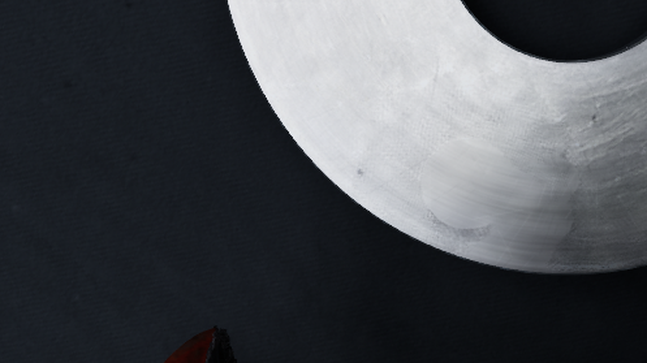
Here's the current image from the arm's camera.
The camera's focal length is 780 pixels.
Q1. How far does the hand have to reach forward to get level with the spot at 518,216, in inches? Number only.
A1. 1.6

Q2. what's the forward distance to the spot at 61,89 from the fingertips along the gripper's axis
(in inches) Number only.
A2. 3.3

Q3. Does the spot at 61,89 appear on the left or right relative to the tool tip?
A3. left

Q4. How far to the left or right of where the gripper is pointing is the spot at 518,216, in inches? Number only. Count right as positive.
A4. +0.6

